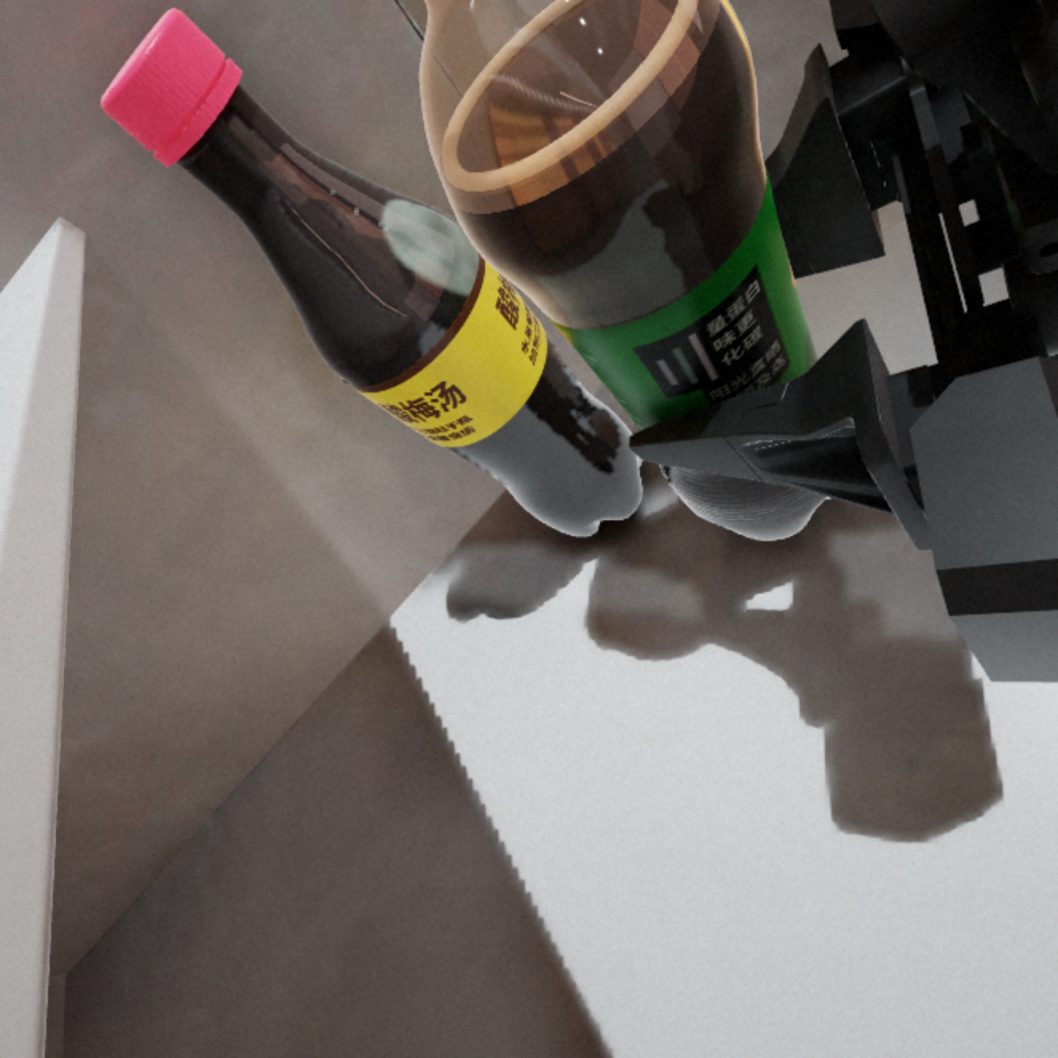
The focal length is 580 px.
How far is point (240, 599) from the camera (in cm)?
30.2
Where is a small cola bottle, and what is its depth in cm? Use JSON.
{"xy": [449, 343], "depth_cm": 18.1}
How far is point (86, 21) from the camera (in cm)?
16.8
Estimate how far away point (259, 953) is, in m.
0.311
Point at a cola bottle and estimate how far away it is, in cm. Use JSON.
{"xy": [570, 91], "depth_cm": 9.5}
